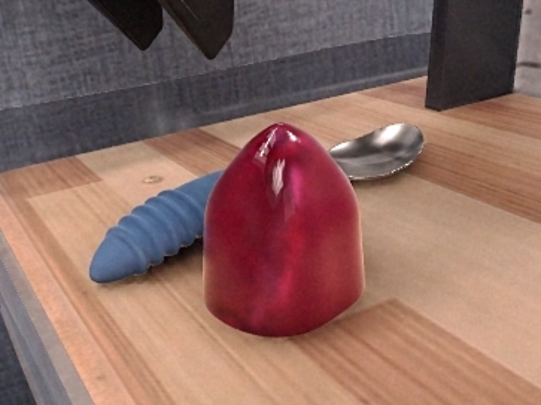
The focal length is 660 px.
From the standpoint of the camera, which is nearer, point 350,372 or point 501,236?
point 350,372

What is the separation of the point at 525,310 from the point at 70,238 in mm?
132

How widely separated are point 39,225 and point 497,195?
0.15 meters

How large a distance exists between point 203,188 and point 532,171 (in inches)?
4.62

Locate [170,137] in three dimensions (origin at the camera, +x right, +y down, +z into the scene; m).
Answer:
(-0.047, -0.030, 0.304)

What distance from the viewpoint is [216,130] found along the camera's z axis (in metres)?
0.31

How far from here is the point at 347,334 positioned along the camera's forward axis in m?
0.15

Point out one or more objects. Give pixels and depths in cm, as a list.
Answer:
- blue spoon [158,218]: 17.9 cm
- red rounded cone [289,203]: 14.0 cm

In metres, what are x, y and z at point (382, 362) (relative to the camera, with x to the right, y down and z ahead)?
(0.023, 0.034, 0.139)

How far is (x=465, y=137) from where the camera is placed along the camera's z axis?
27.6 cm

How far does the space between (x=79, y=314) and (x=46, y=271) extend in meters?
0.03

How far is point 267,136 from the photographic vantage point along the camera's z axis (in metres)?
0.14

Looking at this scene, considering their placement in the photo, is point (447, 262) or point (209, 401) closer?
point (209, 401)

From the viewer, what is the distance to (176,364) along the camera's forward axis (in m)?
0.14

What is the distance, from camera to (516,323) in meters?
0.15

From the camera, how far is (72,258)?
0.631 feet

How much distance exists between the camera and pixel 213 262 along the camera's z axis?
0.15 metres

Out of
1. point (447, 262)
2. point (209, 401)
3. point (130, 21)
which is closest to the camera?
point (209, 401)
